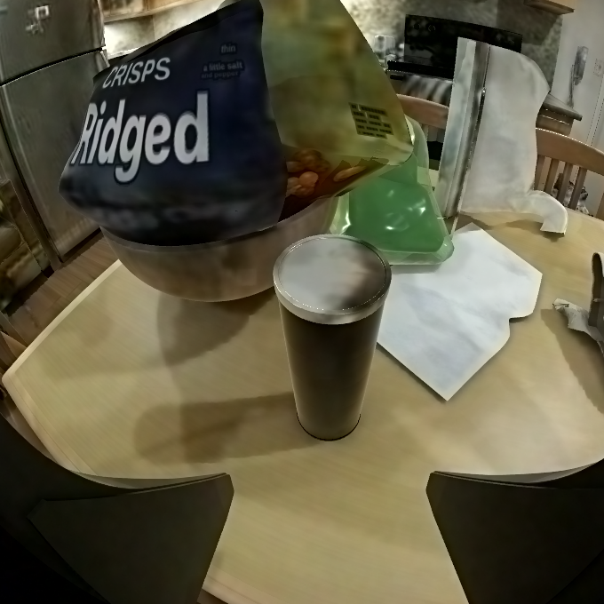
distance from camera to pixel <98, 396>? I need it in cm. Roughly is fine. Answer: 29 centimeters
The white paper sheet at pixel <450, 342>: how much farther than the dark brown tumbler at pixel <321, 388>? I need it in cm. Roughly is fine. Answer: 13 centimeters
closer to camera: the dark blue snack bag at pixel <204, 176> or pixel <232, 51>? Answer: pixel <232, 51>
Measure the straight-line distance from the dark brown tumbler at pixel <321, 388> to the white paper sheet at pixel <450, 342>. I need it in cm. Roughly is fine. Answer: 19 centimeters
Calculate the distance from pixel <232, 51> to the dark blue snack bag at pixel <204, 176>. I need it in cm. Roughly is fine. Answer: 7 centimeters
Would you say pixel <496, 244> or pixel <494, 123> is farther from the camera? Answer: pixel <496, 244>
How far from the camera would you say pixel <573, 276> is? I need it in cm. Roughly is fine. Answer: 36 centimeters
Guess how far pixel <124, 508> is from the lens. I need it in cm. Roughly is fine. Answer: 5 centimeters
